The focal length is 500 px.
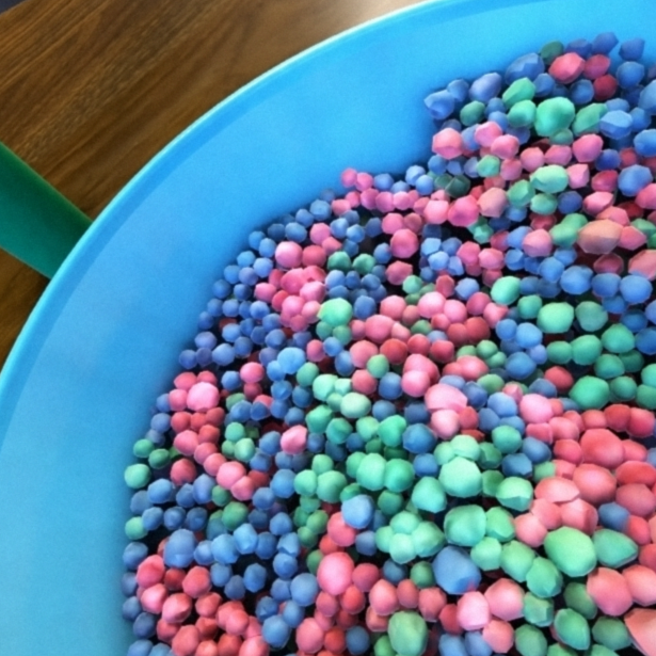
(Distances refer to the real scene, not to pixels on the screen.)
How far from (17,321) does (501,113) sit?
0.603 ft

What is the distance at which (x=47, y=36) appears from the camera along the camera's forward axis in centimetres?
26.9

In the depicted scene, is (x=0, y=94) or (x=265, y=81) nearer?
(x=265, y=81)

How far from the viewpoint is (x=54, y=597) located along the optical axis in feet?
0.28

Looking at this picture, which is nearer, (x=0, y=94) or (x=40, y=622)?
(x=40, y=622)

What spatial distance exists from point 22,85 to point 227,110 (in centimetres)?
22.7

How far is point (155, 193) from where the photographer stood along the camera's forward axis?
102 millimetres

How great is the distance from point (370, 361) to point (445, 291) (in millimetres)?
22

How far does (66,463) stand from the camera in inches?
3.75

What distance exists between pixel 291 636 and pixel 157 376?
0.192 ft

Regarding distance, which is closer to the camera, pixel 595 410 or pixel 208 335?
pixel 595 410

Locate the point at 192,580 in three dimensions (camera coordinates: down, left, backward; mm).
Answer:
(46, 25, -92)

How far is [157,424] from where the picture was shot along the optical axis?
0.11 meters

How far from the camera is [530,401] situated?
90 mm

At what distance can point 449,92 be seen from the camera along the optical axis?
0.332ft

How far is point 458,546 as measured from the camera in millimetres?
85

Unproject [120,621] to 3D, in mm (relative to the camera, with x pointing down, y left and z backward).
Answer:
(54, 39, -93)
